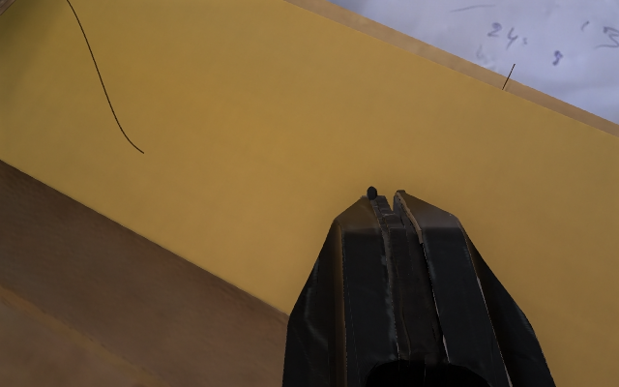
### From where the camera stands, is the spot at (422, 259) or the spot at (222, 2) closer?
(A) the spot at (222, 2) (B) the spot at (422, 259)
(B) the spot at (422, 259)

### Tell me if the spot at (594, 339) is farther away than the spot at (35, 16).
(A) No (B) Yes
(A) No

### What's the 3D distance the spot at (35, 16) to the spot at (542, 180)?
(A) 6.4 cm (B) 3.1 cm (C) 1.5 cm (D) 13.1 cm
(D) 13.1 cm

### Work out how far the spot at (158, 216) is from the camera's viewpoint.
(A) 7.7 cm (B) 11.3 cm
(B) 11.3 cm

